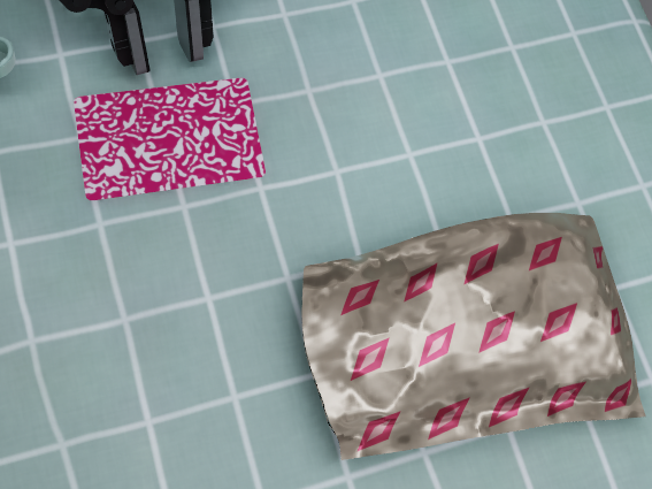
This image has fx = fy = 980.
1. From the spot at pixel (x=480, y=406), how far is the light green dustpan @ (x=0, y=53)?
Approximately 269 mm
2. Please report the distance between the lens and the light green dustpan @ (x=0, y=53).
Approximately 450 mm
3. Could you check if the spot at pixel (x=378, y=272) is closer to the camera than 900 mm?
Yes
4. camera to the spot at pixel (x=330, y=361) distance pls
Approximately 427 mm
